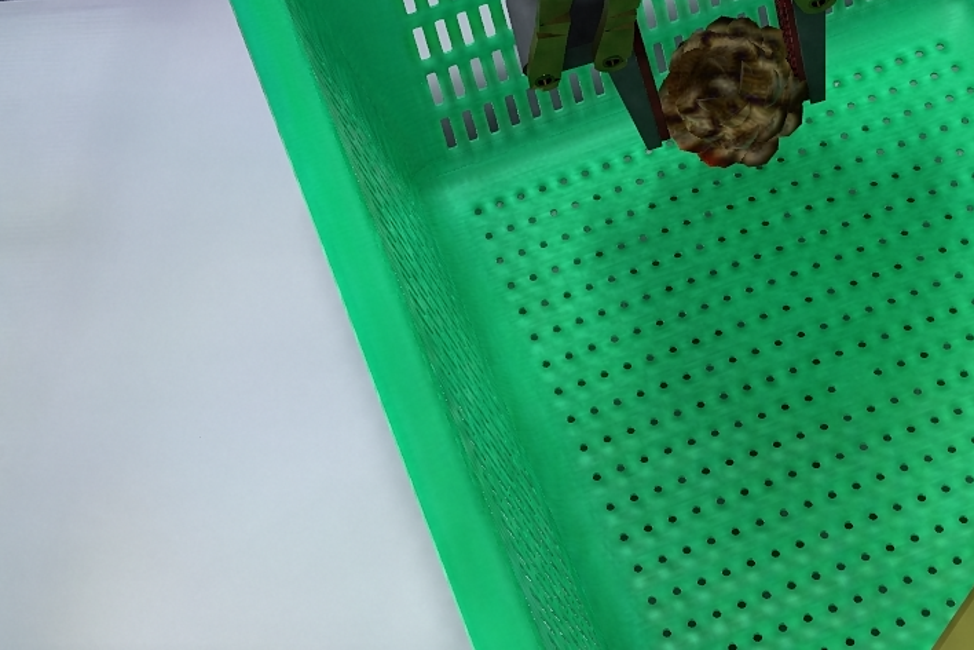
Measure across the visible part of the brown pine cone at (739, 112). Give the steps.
Real span ~ 4.5 cm
Edges: (700, 31), (764, 163)
Span in the image = sqrt((764 - 700)**2 + (163 - 31)**2) = 147 px
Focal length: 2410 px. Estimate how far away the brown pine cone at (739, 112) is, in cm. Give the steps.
Distance = focal length * real span / span in the image = 2410 * 4.5 / 147 = 73.8 cm
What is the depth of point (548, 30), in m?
0.65
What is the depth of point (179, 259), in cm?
78.6
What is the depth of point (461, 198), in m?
0.78
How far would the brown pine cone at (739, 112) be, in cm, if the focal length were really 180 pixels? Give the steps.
Distance = focal length * real span / span in the image = 180 * 4.5 / 147 = 5.5 cm
